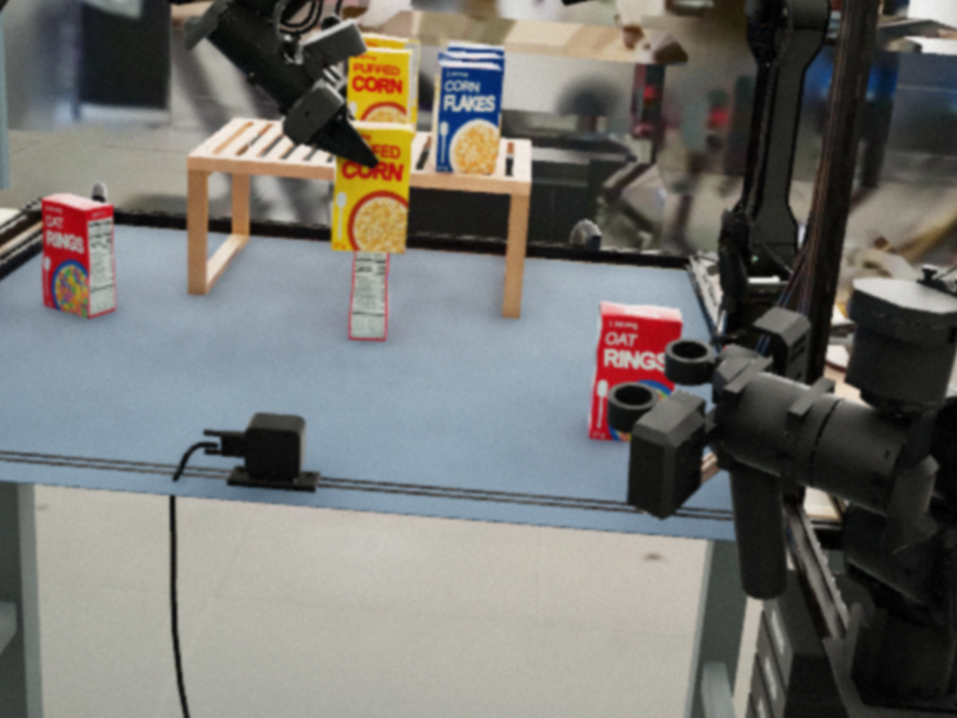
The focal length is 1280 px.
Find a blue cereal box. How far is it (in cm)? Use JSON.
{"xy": [457, 84], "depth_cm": 146.9}
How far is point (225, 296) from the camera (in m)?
1.531
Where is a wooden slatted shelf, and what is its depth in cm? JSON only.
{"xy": [229, 143], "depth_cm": 159.9}
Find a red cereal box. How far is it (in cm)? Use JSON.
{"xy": [70, 251], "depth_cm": 141.6}
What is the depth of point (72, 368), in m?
1.285
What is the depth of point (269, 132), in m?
1.643
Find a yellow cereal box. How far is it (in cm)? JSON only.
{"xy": [377, 221], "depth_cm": 129.5}
